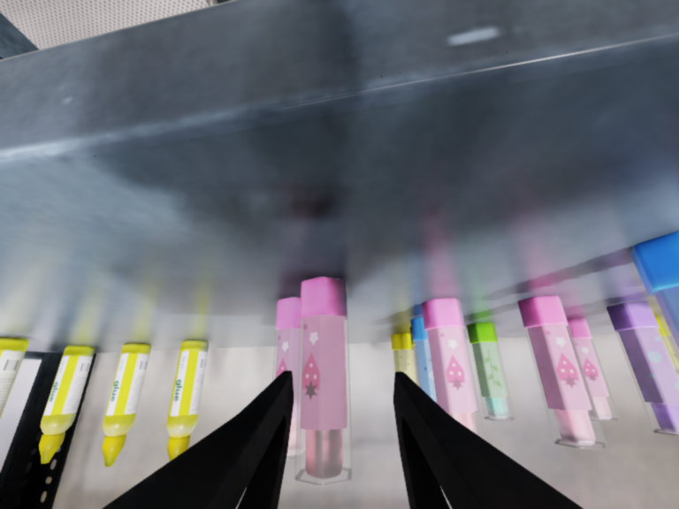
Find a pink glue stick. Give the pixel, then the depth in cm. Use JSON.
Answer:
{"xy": [564, 407], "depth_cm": 14.7}

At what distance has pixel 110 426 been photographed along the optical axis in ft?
1.002

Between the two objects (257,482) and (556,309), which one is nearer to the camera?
(257,482)

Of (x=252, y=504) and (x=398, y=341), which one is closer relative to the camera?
(x=252, y=504)

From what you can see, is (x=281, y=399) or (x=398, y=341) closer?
(x=281, y=399)

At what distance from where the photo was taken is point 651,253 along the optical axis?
97mm

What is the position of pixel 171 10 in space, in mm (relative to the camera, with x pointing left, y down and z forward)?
(204, -296, 351)

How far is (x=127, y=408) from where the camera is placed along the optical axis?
0.316m

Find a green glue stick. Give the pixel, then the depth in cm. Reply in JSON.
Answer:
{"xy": [502, 411], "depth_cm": 22.7}

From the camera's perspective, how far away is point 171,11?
35.2 centimetres

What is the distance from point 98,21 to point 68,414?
47.5 cm

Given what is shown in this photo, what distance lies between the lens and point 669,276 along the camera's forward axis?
3.63 inches

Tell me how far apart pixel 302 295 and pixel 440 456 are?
82 millimetres

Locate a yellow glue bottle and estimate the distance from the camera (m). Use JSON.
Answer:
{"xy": [186, 390], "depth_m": 0.304}

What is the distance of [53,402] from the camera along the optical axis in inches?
12.96

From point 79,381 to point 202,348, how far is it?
16.6 cm

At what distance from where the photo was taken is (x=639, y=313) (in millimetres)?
185

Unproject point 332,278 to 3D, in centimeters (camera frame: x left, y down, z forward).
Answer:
(0.3, 1.1, 12.9)

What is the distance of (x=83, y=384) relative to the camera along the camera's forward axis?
0.353 meters

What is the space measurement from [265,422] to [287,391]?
0.025 metres

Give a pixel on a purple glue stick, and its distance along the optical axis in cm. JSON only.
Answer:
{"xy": [644, 326], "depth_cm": 18.2}
